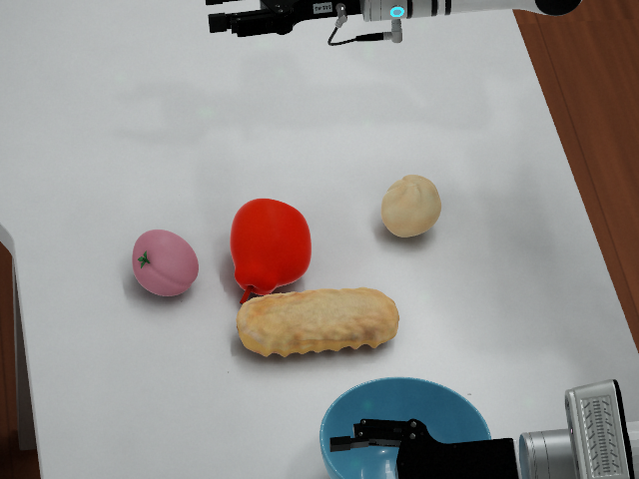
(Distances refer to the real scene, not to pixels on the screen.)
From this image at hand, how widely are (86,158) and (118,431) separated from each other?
14.77 inches

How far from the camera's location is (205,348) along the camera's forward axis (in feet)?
7.71

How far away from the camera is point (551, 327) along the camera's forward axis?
7.872ft

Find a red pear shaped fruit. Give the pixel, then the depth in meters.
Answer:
(259, 247), 2.383 meters

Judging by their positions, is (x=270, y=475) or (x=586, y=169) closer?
(x=270, y=475)

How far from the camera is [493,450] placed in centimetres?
203.5

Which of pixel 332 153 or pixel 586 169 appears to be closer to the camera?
pixel 332 153

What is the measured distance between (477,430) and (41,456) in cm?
38.9

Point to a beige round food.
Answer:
(422,206)

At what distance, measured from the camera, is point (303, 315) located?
2.34 m

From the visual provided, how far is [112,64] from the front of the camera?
2.65m

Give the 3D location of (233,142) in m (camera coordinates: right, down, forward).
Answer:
(-0.088, -0.099, 2.569)

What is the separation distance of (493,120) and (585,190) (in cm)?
107.1

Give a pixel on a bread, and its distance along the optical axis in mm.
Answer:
(309, 312), 2346 mm

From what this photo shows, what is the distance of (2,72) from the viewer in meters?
2.63

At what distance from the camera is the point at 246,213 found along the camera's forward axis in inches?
94.59

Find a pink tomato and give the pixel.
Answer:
(167, 261)

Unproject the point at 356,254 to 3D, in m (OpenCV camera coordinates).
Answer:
(0.037, 0.015, 2.457)

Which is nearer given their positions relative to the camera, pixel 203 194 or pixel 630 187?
pixel 203 194

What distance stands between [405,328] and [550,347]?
138 mm

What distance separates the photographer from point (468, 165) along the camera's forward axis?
256.5 cm
